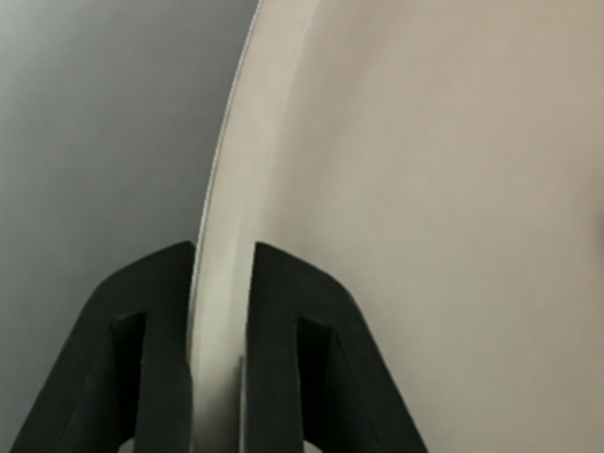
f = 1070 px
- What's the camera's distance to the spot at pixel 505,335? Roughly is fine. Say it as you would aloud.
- Eleven centimetres
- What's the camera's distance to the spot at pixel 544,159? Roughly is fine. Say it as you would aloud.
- Twelve centimetres
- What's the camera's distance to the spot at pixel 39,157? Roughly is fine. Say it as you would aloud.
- Fifteen centimetres
